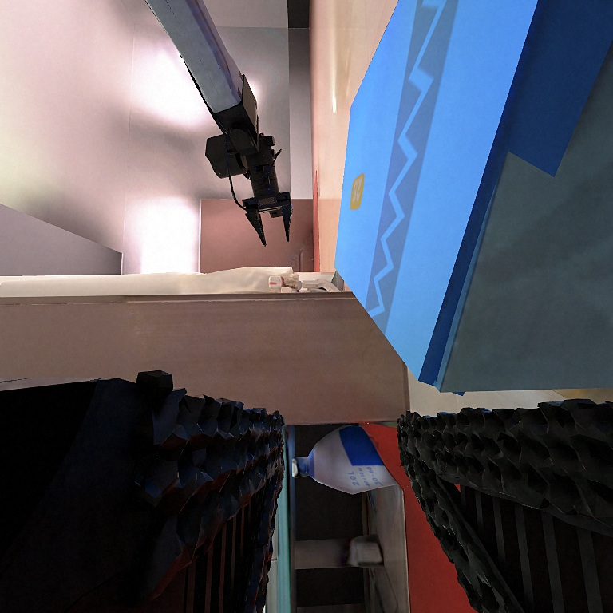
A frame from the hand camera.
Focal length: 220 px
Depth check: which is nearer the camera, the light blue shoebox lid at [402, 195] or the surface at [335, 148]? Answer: the light blue shoebox lid at [402, 195]
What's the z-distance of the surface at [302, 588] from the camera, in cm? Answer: 100.4 cm
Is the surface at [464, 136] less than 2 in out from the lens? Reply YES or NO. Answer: NO
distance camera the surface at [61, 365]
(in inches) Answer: 21.8 in
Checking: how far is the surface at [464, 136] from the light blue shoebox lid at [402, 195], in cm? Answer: 5.1 cm
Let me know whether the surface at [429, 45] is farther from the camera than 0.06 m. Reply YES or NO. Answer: YES
